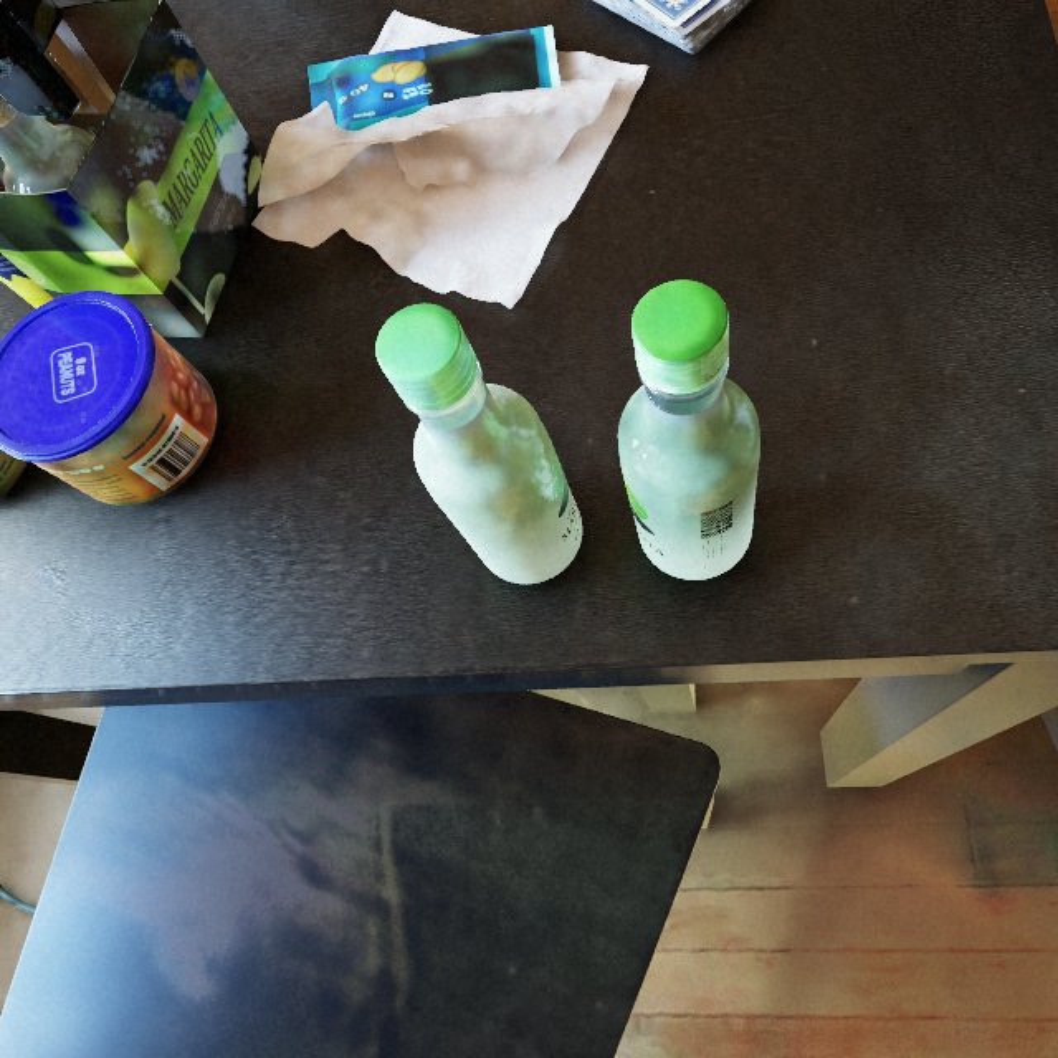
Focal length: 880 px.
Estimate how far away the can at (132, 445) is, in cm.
42.7
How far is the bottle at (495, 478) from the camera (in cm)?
31.4
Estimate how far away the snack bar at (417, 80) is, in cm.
50.0
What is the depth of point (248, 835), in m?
0.665
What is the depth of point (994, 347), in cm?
38.3
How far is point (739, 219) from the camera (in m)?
0.432
